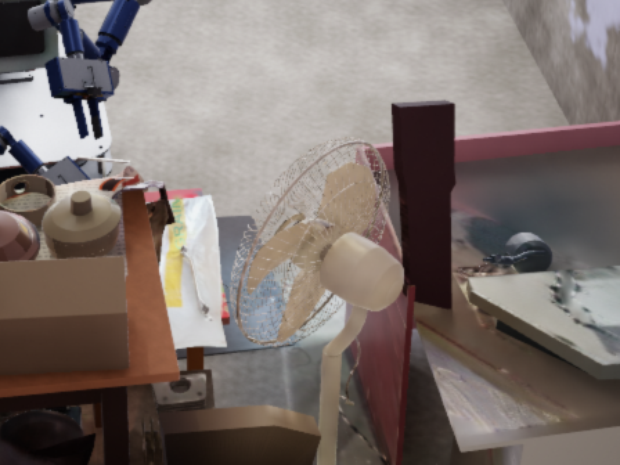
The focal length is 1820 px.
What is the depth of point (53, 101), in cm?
487.6
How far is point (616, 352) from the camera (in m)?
3.831
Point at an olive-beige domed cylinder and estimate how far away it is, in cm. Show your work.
Location: (86, 216)
Edges: (41, 224), (120, 224)
Span in the image = 120 − 41 = 79 px
Actual span ≈ 15.9 cm
Depth = focal length × actual span ÷ span in the image = 1820 × 15.9 ÷ 79 = 366.3 cm
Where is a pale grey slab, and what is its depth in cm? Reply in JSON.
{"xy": [554, 306], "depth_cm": 393.0}
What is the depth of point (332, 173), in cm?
362.4
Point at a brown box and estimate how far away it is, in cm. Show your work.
Location: (29, 309)
Edges: (51, 259), (56, 372)
Span in the image = √((56 − 51)² + (372 − 259)²) = 113 px
Actual span ≈ 21.6 cm
Depth = focal length × actual span ÷ span in the image = 1820 × 21.6 ÷ 113 = 347.9 cm
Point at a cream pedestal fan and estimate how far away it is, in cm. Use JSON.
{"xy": [349, 211], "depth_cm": 383.2}
